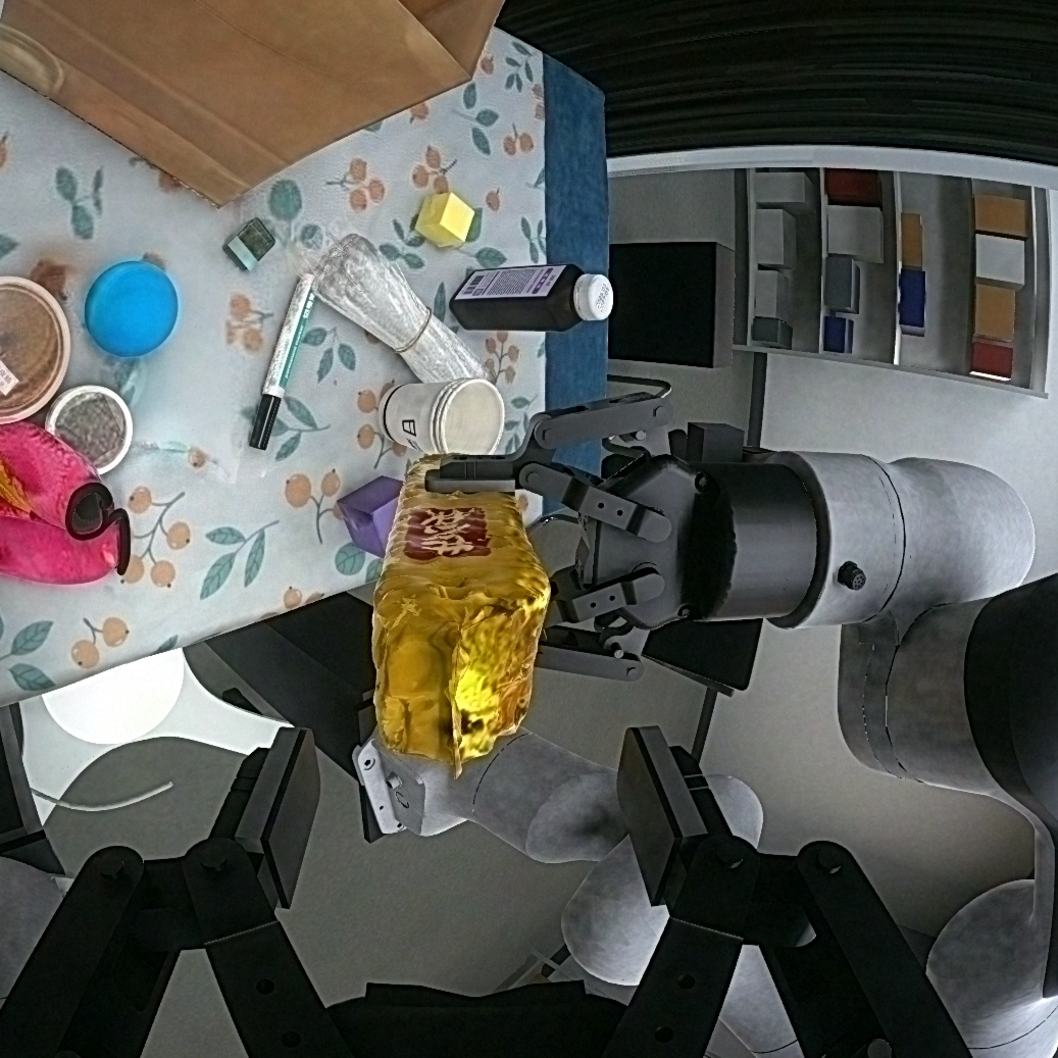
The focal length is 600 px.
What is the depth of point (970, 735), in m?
0.170
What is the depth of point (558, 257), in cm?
67.3
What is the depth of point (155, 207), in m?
0.347
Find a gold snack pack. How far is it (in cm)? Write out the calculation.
Pixel: (440, 703)
Endpoints: (373, 599), (540, 632)
Size in the image = sqrt((540 - 373)^2 + (632 - 599)^2) = 170 px
Real size ≈ 4.7 cm
Depth = focal length * real size / size in the image = 600 * 4.7 / 170 = 16.6 cm
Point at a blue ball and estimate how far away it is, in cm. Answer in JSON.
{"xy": [134, 308], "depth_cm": 30.5}
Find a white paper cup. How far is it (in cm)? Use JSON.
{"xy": [414, 415], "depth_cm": 49.0}
